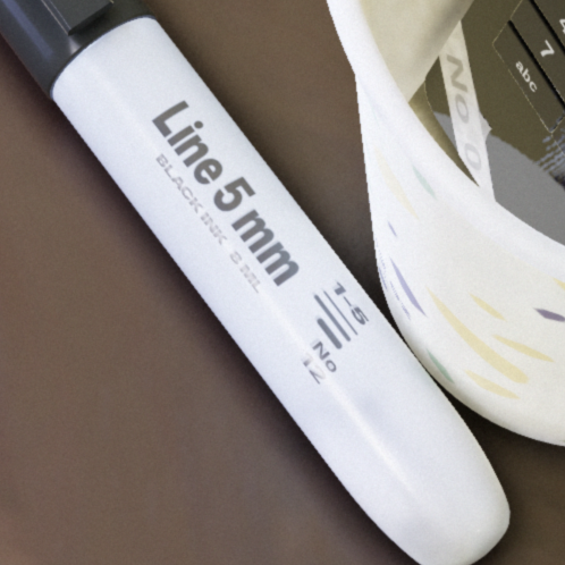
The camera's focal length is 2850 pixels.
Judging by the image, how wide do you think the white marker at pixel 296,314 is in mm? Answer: 18 mm.
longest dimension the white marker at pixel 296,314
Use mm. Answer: 85 mm.
